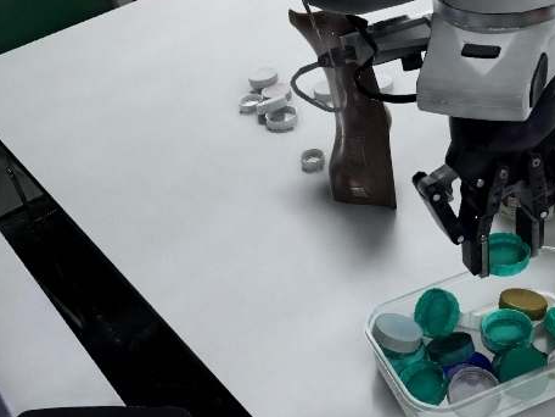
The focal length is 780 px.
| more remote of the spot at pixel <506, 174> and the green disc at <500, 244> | green disc at <500, 244> |
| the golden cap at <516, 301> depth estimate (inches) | 25.0 |
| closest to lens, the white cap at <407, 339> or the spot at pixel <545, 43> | spot at pixel <545, 43> |
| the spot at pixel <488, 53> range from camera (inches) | 16.9 |
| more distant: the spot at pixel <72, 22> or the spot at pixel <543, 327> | spot at pixel <72, 22> |
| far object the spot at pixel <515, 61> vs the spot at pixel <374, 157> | spot at pixel <374, 157> |
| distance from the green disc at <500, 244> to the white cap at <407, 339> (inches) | 4.2 |
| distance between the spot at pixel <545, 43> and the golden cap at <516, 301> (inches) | 10.7 |
